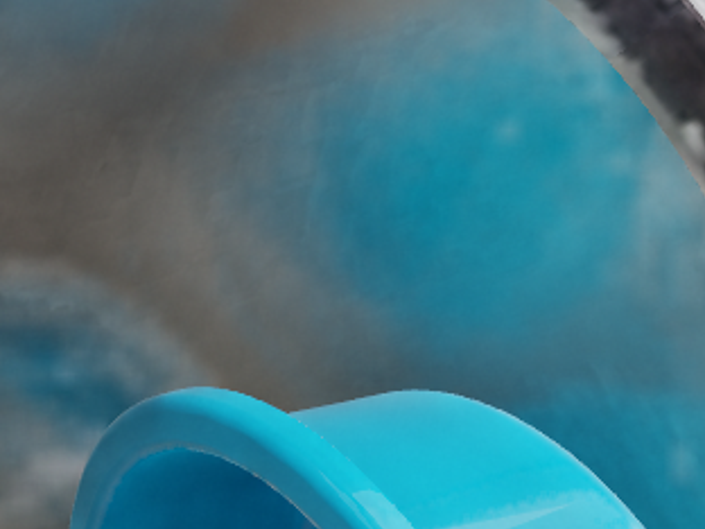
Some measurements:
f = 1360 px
Prompt: Determine the distance from the spot at (x=163, y=385) to the spot at (x=568, y=389). In millimeters, please. Reply in plain English.
Response: Going straight from the spot at (x=163, y=385) to the spot at (x=568, y=389) covers 80 mm.

Prompt: How far is the spot at (x=46, y=229) from where the picture was taken (millimeters)? Reply in plain English.
Response: Measured from the camera, the spot at (x=46, y=229) is 226 mm away.

Prompt: Calculate the distance from the spot at (x=364, y=247) to the spot at (x=577, y=84). In millimeters, please. Reply in plain English.
Response: distance from the spot at (x=364, y=247) to the spot at (x=577, y=84) is roughly 46 mm

Prompt: How far is the spot at (x=163, y=385) from me, looking through this camera (millimeters)? Reply in plain English.
Response: The spot at (x=163, y=385) lies at roughly 253 mm from the camera.

